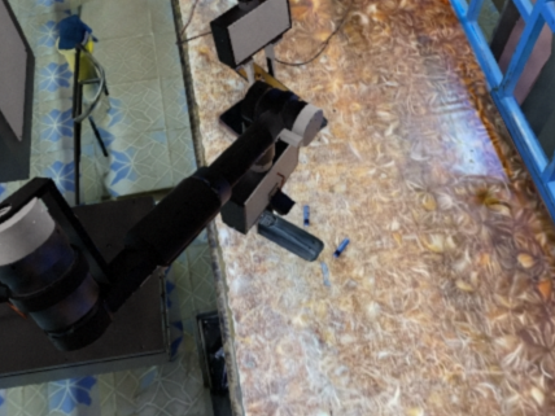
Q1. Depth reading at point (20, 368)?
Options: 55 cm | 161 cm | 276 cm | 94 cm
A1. 161 cm

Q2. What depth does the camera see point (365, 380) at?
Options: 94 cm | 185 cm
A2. 94 cm

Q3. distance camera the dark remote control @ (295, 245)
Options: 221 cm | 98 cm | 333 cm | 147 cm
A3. 98 cm

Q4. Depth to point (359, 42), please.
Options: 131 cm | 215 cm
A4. 131 cm

